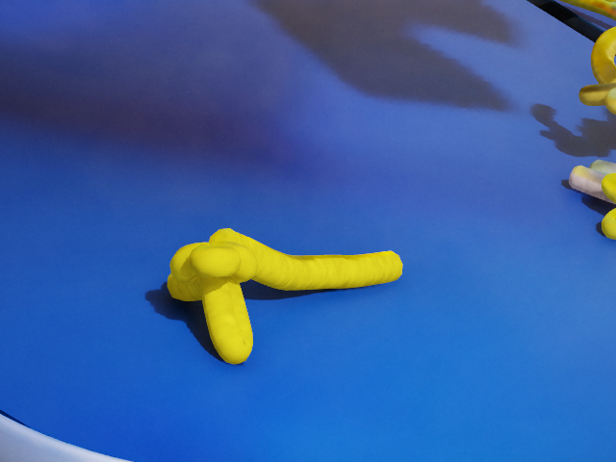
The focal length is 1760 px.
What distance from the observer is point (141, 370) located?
37.0 centimetres

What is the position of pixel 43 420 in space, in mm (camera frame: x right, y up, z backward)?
(-51, -36, -341)

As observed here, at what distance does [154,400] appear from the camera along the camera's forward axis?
0.358m

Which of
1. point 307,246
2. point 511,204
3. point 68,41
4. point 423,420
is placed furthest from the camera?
point 68,41

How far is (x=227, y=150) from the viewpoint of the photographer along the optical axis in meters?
0.515

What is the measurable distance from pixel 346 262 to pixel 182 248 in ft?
0.191

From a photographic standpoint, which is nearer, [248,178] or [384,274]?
[384,274]

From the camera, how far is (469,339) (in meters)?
0.424

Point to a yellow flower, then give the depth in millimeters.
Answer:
(209, 283), 385 millimeters

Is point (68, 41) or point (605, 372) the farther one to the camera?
point (68, 41)

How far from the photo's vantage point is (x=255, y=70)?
600mm

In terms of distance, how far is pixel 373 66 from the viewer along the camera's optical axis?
639 mm

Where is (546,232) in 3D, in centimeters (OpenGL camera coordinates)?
(6.9, 0.0, -51.0)

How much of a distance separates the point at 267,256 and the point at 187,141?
117mm

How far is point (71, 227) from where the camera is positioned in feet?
1.424

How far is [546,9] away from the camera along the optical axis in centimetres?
82.6

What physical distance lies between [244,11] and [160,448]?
35.6cm

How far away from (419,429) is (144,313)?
6.9 centimetres
